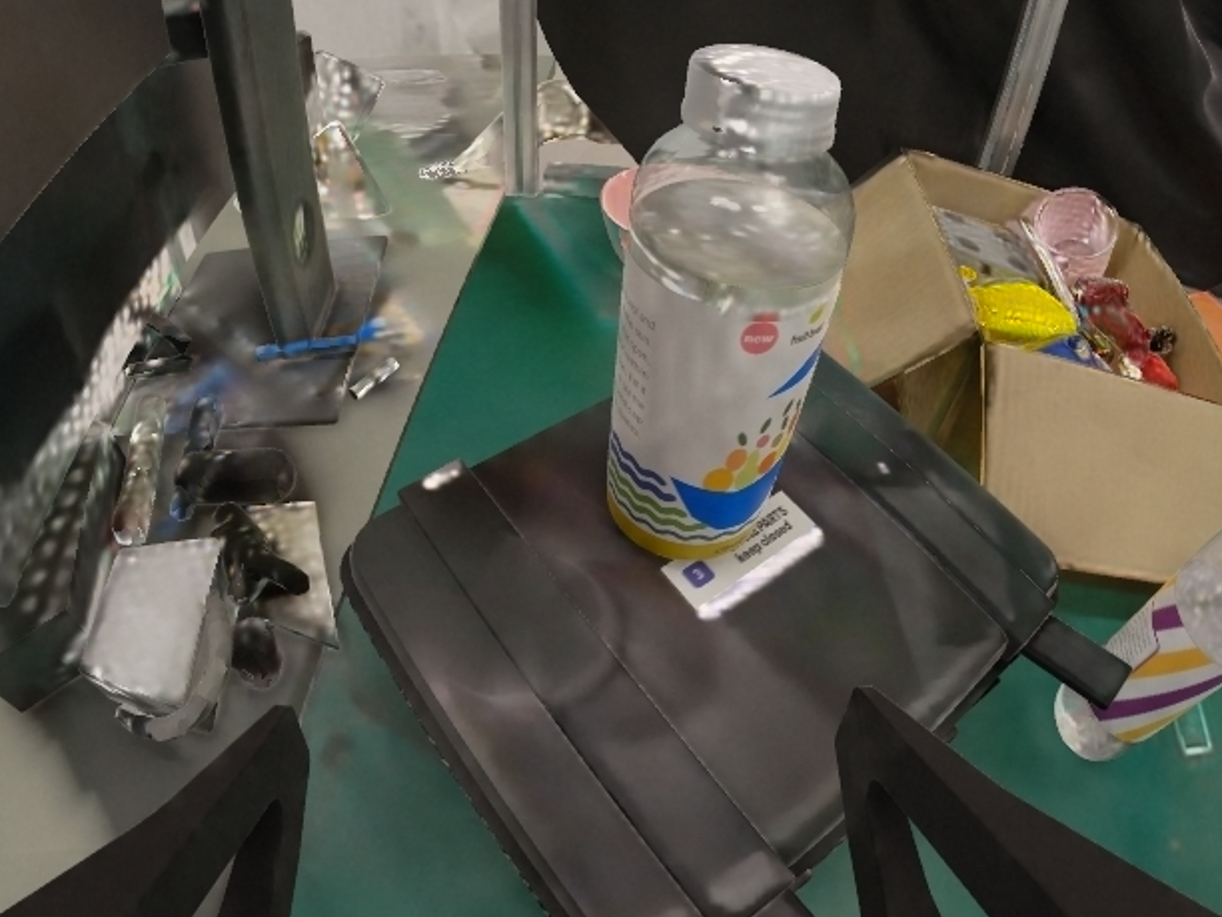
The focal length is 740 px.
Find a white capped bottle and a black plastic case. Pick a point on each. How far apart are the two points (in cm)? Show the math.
White capped bottle: pixel (683, 476), depth ≈ 23.8 cm
Black plastic case: pixel (602, 748), depth ≈ 23.2 cm
Offset across the image ≈ 9.3 cm
Depth offset = 23.8 − 23.2 = 0.6 cm
Distance = √(offset across the image² + depth offset²) = √(9.3² + 0.6²) = 9.3 cm
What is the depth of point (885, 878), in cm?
9.0
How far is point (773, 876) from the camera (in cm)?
20.3
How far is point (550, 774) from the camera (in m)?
0.23
